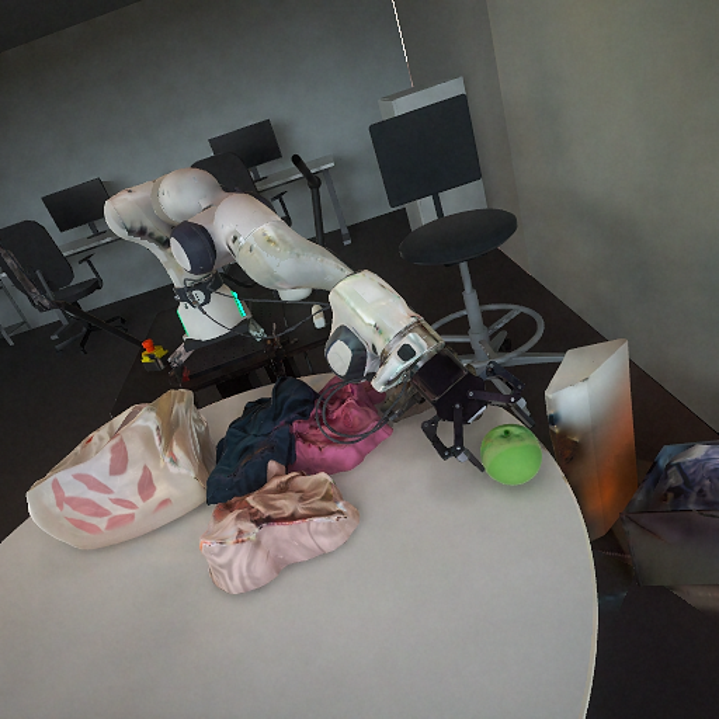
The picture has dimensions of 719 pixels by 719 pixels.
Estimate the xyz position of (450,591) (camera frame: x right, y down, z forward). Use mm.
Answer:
(103, 265, 604)

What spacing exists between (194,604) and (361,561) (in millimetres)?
232

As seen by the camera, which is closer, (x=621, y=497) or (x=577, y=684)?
(x=577, y=684)

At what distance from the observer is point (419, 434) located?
0.875 m

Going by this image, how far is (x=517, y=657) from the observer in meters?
0.518

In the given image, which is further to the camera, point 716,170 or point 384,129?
point 384,129

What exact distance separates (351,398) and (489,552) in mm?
375

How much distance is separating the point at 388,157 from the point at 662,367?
4.143 ft

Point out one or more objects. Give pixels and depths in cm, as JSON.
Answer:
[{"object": "stop button", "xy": [149, 360], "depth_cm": 138.1}, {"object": "bag", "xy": [96, 497], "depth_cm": 81.8}, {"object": "green apple", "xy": [507, 444], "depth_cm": 68.5}, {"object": "dark blue cloth", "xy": [246, 461], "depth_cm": 85.5}]

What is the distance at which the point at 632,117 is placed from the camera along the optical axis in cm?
159.8

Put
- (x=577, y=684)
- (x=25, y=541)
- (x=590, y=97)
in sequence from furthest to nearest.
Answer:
(x=590, y=97) → (x=25, y=541) → (x=577, y=684)

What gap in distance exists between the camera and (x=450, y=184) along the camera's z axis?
2.085 m

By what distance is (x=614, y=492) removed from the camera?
4.755 feet

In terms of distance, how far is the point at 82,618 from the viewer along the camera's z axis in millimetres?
742

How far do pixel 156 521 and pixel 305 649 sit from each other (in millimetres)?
382

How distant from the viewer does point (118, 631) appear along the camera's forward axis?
0.701m

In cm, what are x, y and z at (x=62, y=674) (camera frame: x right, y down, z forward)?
(-37.5, 39.8, 66.7)

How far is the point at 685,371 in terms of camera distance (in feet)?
5.691
